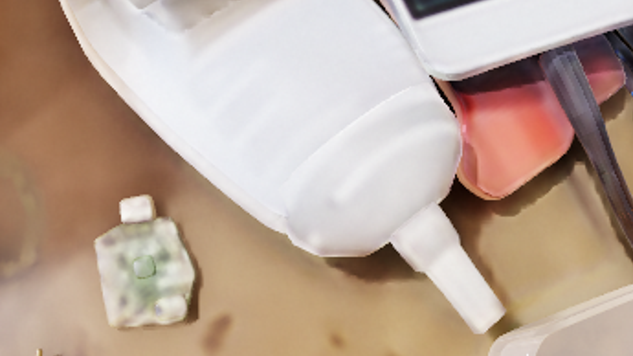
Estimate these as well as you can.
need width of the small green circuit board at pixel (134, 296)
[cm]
2.1 cm
